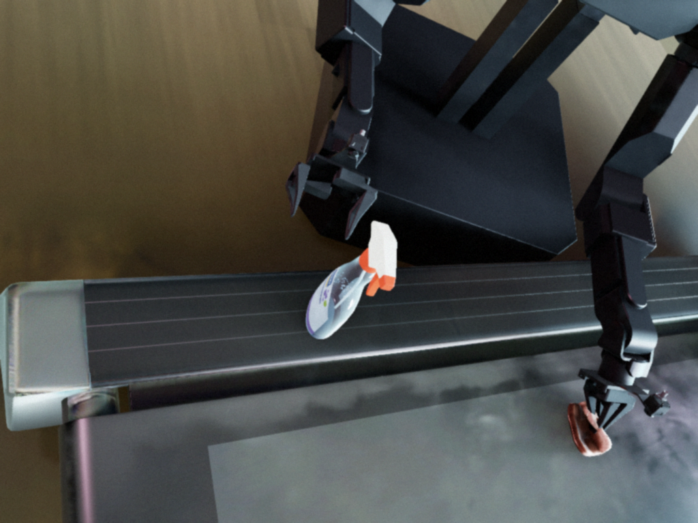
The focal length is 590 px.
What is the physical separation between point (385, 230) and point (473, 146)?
669 millimetres

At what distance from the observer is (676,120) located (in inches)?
40.83

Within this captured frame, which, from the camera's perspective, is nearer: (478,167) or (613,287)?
(613,287)

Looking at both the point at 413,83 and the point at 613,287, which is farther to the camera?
the point at 413,83

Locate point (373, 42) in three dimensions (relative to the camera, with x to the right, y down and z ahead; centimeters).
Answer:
(4.4, -39.5, 105.7)

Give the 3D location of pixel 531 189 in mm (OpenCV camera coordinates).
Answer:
(420, -166, 1349)

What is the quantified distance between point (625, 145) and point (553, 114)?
0.465 metres

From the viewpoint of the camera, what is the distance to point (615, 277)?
3.331ft

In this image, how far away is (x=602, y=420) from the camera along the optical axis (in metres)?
0.995

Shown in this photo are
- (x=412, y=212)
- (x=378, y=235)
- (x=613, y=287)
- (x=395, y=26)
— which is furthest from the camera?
(x=395, y=26)

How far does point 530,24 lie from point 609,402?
703 millimetres

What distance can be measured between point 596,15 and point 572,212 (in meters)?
0.452

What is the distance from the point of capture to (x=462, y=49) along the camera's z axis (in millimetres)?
1499

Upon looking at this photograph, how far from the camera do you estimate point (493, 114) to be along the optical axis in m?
1.307

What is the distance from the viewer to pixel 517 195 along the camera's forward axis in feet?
4.331

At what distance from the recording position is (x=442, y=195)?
122.4 centimetres

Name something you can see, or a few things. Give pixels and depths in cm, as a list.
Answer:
- clear spray bottle [347, 286]: 80.8 cm
- brown cream slab [585, 440]: 100.8 cm

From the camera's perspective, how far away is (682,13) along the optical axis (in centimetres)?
92.7
